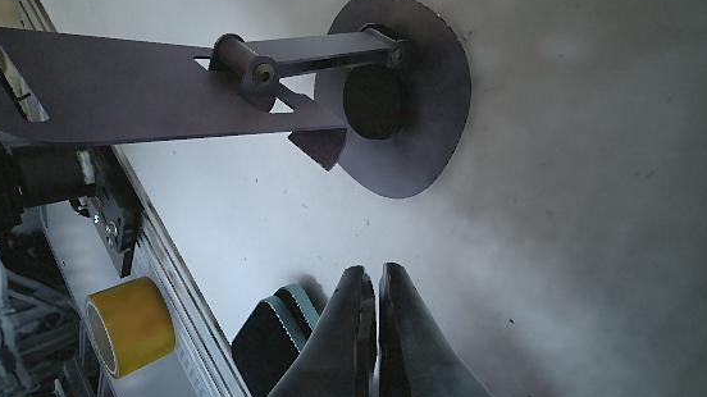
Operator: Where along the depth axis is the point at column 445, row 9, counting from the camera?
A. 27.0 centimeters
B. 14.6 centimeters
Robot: B. 14.6 centimeters
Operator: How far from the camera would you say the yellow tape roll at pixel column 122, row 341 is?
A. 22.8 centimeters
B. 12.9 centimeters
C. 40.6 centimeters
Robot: C. 40.6 centimeters
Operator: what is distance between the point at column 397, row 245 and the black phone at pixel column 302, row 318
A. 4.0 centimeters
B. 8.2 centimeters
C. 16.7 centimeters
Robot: B. 8.2 centimeters
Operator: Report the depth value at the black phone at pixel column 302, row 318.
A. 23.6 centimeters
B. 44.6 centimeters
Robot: A. 23.6 centimeters
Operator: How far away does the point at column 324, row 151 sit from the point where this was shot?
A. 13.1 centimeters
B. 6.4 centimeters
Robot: A. 13.1 centimeters
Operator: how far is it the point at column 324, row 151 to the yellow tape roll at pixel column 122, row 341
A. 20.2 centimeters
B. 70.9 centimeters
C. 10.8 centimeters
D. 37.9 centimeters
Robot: D. 37.9 centimeters
